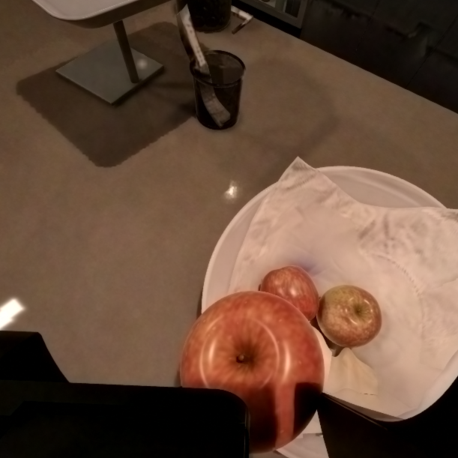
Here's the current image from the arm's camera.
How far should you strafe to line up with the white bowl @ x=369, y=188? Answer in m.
Should be 0.143 m to the right.
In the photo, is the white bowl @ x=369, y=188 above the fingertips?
Yes.
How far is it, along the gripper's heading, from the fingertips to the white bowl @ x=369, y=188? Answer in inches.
8.8 in from the fingertips.
